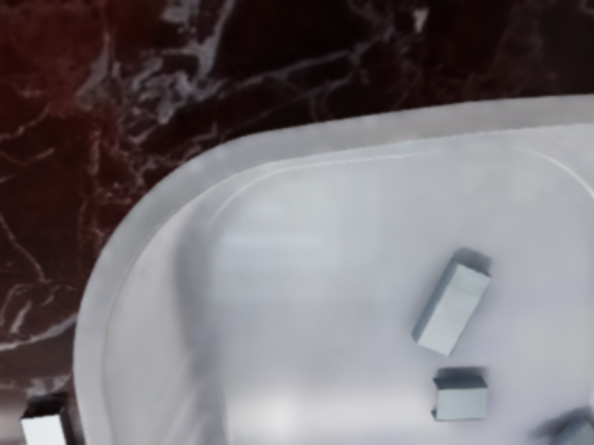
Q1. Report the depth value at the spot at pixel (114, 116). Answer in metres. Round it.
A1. 0.16

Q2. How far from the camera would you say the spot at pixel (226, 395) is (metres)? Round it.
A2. 0.18

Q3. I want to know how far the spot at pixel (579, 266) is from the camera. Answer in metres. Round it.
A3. 0.18

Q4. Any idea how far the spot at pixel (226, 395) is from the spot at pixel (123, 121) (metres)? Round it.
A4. 0.09

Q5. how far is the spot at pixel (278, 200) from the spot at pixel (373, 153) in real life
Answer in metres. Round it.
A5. 0.03

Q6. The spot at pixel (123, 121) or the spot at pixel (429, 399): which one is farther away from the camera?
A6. spot at pixel (429, 399)

